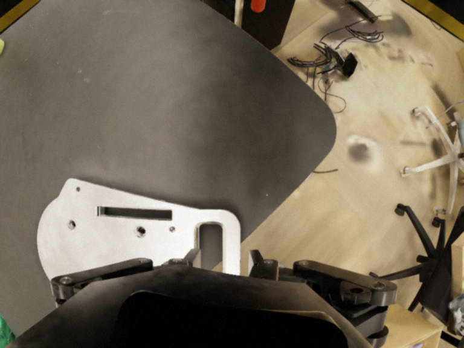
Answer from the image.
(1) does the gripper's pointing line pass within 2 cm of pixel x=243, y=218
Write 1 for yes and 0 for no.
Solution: 0
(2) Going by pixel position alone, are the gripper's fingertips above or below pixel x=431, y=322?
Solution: above
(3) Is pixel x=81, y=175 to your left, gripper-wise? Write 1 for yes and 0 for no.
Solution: 1
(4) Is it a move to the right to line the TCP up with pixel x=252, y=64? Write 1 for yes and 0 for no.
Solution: 1
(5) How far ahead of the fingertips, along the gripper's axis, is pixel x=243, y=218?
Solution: 10 cm
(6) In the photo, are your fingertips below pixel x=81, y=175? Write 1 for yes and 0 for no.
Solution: 1
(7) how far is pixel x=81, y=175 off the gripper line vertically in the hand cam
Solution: up by 7 cm
